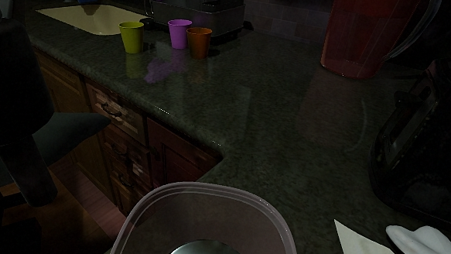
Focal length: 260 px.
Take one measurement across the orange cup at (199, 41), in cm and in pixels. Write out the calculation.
Real span: about 10.8 cm
Edge pixels: (199, 27), (199, 59)
Span in the image = 59 - 27 = 32 px
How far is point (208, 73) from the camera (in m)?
0.755
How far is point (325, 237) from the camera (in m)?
0.339
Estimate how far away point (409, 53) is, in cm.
79.6
